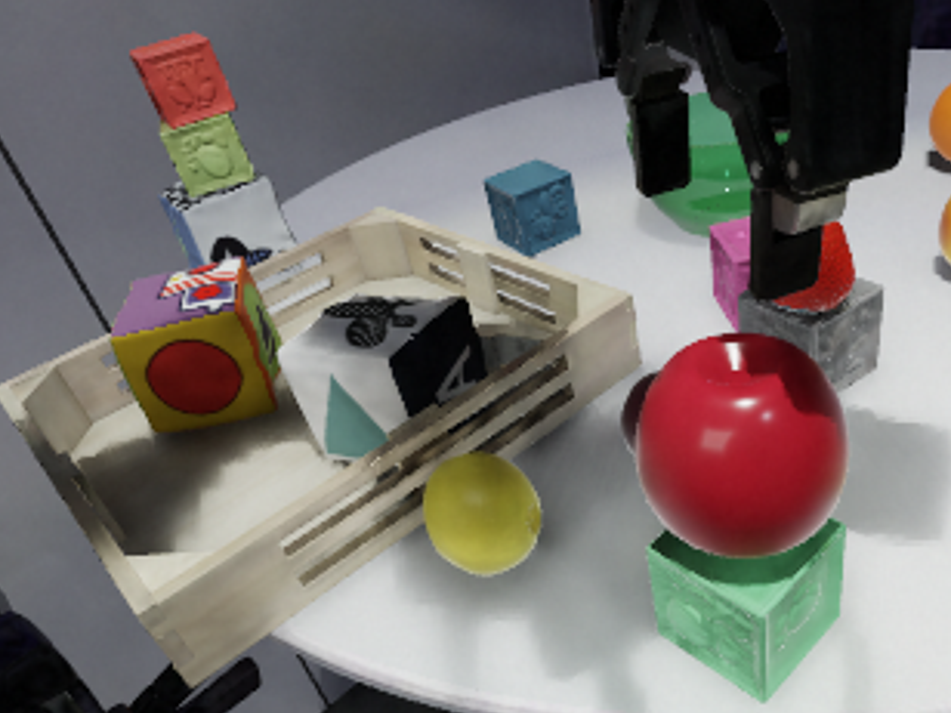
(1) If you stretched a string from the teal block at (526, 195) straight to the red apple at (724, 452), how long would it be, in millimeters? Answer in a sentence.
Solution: The vector from the teal block at (526, 195) to the red apple at (724, 452) has a length of 421 millimeters.
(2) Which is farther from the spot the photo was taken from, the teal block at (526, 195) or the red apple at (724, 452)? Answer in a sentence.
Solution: Of the teal block at (526, 195) and the red apple at (724, 452), the one farther from the camera is the teal block.
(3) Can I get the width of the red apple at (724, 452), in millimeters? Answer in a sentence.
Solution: Side to side, the width of the red apple at (724, 452) is about 71 millimeters.
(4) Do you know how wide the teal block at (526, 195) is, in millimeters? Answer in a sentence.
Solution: A gripper closing on the teal block at (526, 195) needs an opening of about 73 millimeters.
